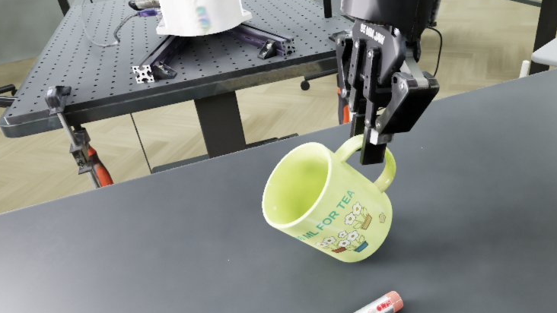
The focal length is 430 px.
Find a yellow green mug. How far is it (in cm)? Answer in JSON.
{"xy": [327, 203], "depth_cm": 36.2}
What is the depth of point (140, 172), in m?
1.993
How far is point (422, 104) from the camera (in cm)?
32.2
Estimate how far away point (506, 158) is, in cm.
56.6
